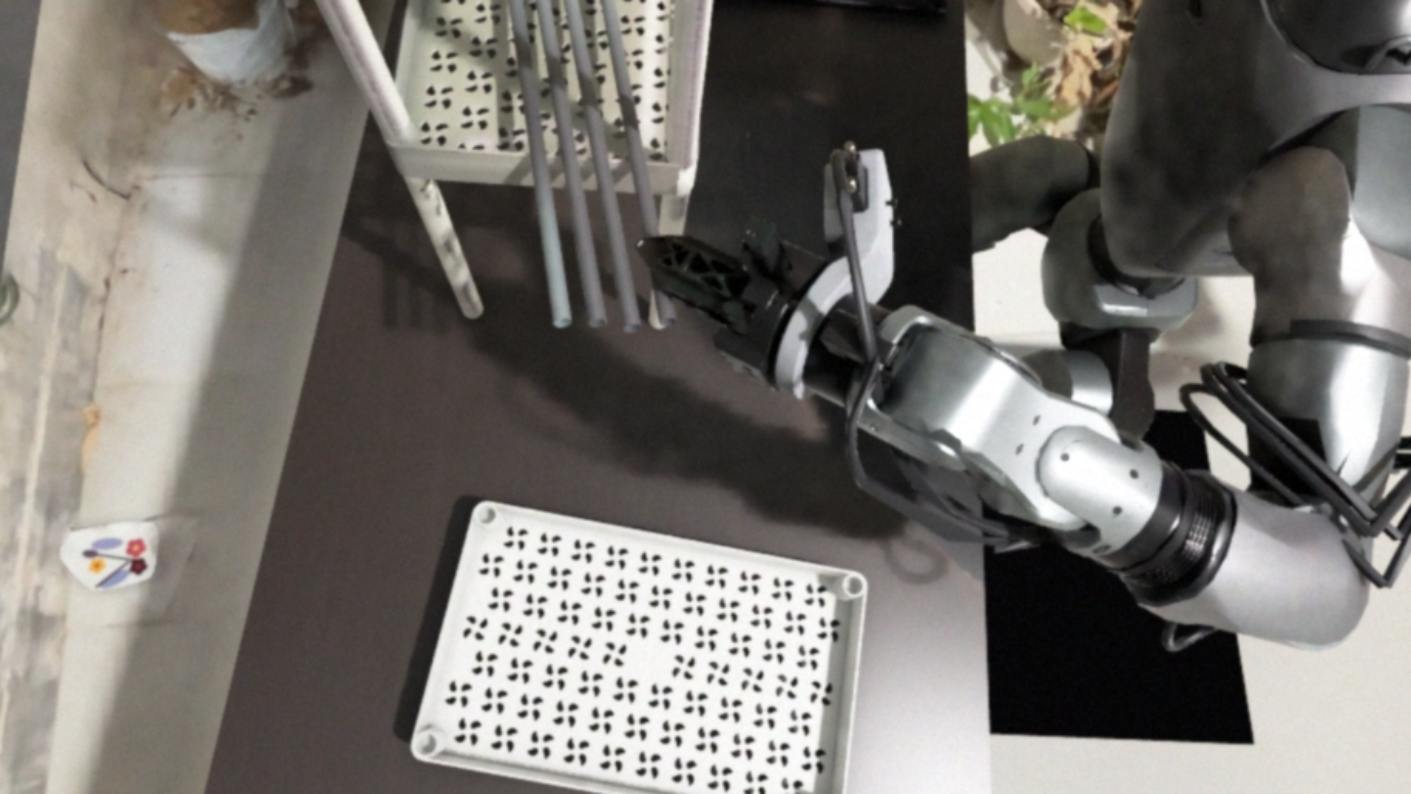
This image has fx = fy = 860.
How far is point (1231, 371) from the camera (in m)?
0.461
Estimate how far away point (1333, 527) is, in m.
0.392
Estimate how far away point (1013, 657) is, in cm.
137.7
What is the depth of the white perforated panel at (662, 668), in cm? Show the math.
Real size ≈ 31.6 cm
Edge pixels: (441, 628), (854, 704)
Size in the image = √((854 - 441)² + (704 - 628)²) = 420 px
Distance = focal length × real size / size in the image = 860 × 31.6 / 420 = 64.7 cm
